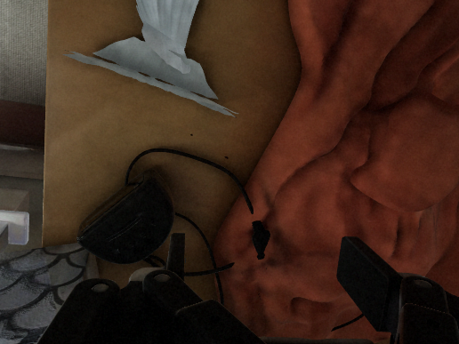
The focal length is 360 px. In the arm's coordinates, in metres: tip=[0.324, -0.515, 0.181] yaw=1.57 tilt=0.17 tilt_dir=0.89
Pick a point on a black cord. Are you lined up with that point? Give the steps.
Black cord: at (127, 176)
Spot straight below the gripper: (195, 137)
Error right in the image ≈ -0.068 m
Error up in the image ≈ -0.037 m
Image right, in the arm's axes = (cos(yaw), sin(yaw)) = (cos(1.57), sin(1.57)) = (0.001, 1.000)
Image up, in the arm's axes = (-sin(yaw), cos(yaw)) = (-1.000, 0.001)
Move = error right × image right + error up × image up = -0.068 × (0.001, 1.000) + (-0.037) × (-1.000, 0.001) = (0.037, -0.068) m
New position = tip + move = (0.324, -0.515) + (0.037, -0.068) = (0.361, -0.583) m
Length of the move = √(0.037² + (-0.068)²) = 0.077 m
Lined up (within 0.02 m)? 0.077 ≥ 0.02, so no
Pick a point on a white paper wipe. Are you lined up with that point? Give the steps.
White paper wipe: at (169, 47)
Spot straight below the gripper: (195, 137)
Error right in the image ≈ -0.029 m
Error up in the image ≈ 0.085 m
Image right, in the arm's axes = (cos(yaw), sin(yaw)) = (cos(1.57), sin(1.57)) = (0.001, 1.000)
Image up, in the arm's axes = (-sin(yaw), cos(yaw)) = (-1.000, 0.001)
Move = error right × image right + error up × image up = -0.029 × (0.001, 1.000) + 0.085 × (-1.000, 0.001) = (-0.085, -0.029) m
New position = tip + move = (0.324, -0.515) + (-0.085, -0.029) = (0.239, -0.544) m
Length of the move = √((-0.085)² + (-0.029)²) = 0.090 m
Lined up (within 0.02 m)? 0.090 ≥ 0.02, so no
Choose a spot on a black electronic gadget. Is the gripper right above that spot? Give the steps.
Black electronic gadget: at (105, 229)
Spot straight below the gripper: (195, 137)
Error right in the image ≈ -0.089 m
Error up in the image ≈ -0.075 m
Image right, in the arm's axes = (cos(yaw), sin(yaw)) = (cos(1.57), sin(1.57)) = (0.001, 1.000)
Image up, in the arm's axes = (-sin(yaw), cos(yaw)) = (-1.000, 0.001)
Move = error right × image right + error up × image up = -0.089 × (0.001, 1.000) + (-0.075) × (-1.000, 0.001) = (0.075, -0.089) m
New position = tip + move = (0.324, -0.515) + (0.075, -0.089) = (0.399, -0.604) m
Length of the move = √(0.075² + (-0.089)²) = 0.116 m
Lined up (within 0.02 m)? 0.116 ≥ 0.02, so no
